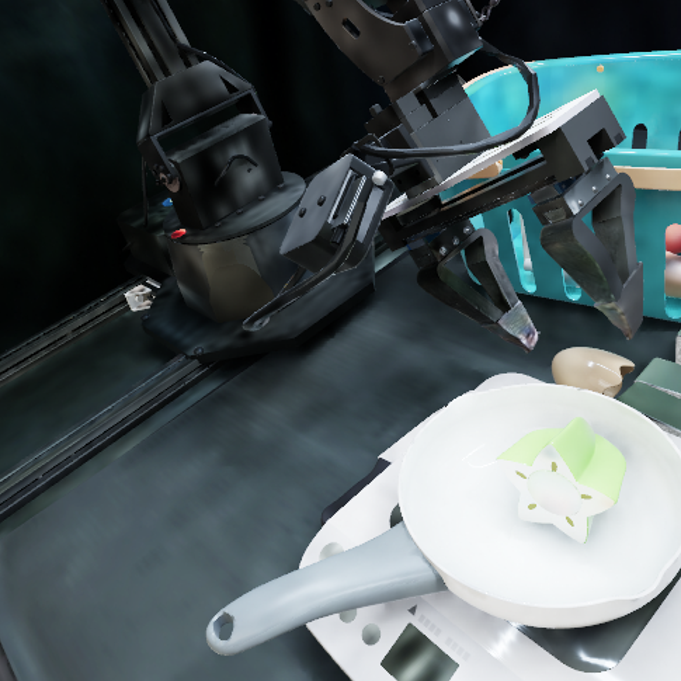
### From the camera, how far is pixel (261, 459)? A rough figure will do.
The camera is 42 centimetres from pixel (261, 459).

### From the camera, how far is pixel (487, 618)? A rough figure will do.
The camera is 27 centimetres from pixel (487, 618).

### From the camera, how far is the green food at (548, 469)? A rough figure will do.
The camera is 28 centimetres from the green food at (548, 469).

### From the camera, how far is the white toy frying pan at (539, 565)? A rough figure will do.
The camera is 28 centimetres from the white toy frying pan at (539, 565).

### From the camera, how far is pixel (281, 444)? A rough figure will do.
The camera is 43 centimetres from pixel (281, 444).

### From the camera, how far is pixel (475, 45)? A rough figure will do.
The camera is 31 centimetres from pixel (475, 45).

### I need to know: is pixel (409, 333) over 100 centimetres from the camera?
Nope

